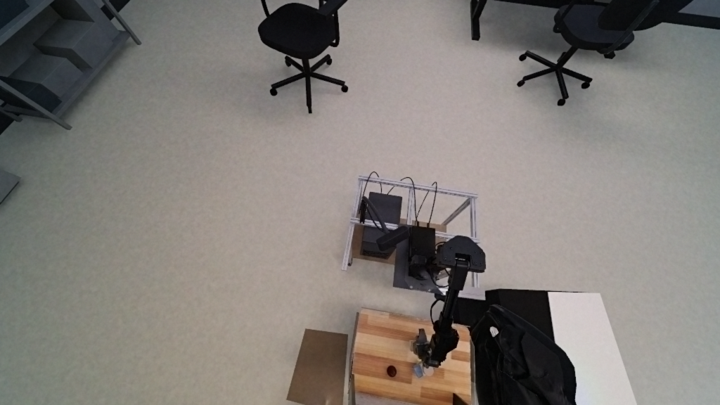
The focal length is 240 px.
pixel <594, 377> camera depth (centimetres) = 85.7
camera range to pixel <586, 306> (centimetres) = 95.4
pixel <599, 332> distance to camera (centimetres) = 91.8
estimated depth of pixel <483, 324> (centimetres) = 102.3
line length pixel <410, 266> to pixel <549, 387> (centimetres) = 58.6
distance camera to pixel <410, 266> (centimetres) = 89.4
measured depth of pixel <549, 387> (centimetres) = 80.2
